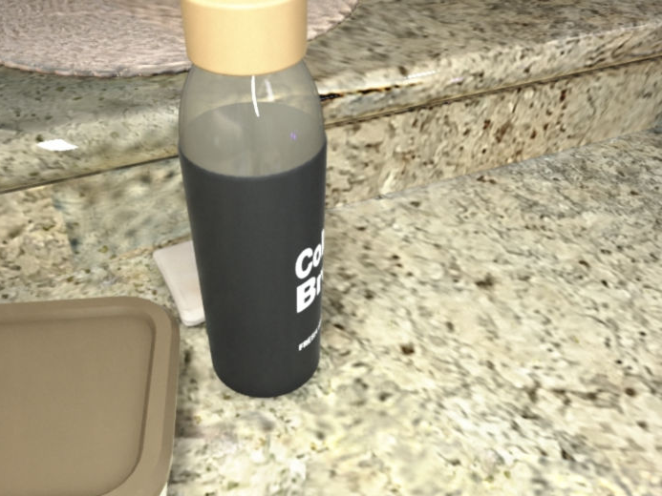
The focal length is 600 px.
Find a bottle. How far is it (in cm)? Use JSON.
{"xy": [267, 151], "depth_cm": 25.0}
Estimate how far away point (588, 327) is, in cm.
40.8
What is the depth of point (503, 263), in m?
0.457
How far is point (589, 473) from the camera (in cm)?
33.0
